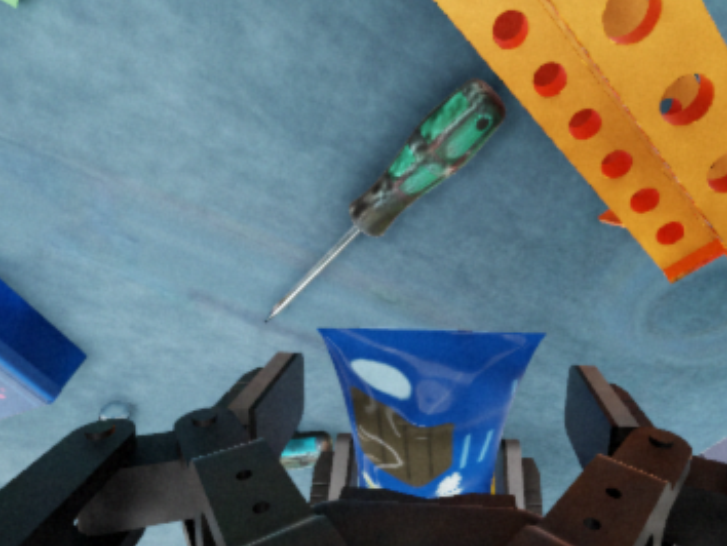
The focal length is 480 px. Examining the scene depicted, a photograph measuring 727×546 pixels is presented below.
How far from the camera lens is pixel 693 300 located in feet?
0.832

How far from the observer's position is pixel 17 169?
26.4cm

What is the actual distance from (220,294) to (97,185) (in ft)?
0.270

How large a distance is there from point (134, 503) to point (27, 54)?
0.675ft

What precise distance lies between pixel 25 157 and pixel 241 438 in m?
0.224

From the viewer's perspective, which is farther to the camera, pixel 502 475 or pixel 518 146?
pixel 518 146

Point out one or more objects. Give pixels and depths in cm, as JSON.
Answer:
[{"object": "blue cookie packet", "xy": [426, 403], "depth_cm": 13.0}]

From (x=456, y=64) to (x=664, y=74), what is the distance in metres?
0.113

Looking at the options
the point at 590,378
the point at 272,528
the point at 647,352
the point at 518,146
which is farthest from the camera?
the point at 647,352

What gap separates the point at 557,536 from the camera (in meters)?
0.064

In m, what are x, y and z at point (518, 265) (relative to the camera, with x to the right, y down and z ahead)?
(0.089, -0.004, 0.256)

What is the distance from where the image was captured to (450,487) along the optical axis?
155 mm

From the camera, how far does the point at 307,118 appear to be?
223 millimetres

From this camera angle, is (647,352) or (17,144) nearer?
(17,144)

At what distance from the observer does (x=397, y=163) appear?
0.214 metres

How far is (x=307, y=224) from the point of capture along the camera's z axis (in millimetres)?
259

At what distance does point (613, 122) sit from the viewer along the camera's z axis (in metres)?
0.147

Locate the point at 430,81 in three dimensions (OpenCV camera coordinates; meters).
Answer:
(0.031, -0.083, 0.204)
